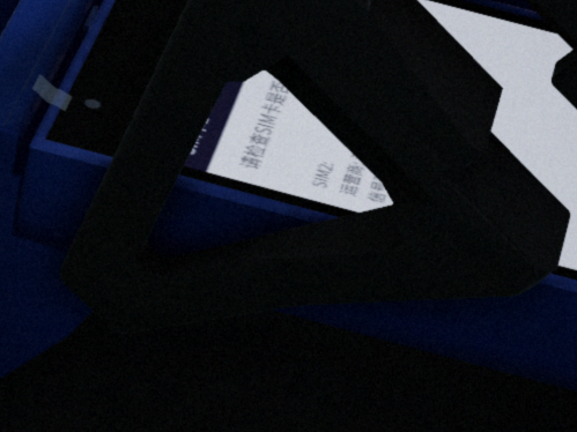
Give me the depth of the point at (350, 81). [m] 0.429
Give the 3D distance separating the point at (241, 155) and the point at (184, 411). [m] 0.059
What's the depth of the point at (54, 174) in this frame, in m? 0.477
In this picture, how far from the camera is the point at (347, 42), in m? 0.426
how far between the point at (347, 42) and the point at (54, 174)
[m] 0.070
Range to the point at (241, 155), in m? 0.484
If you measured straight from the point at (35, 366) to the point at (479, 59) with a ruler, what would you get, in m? 0.093
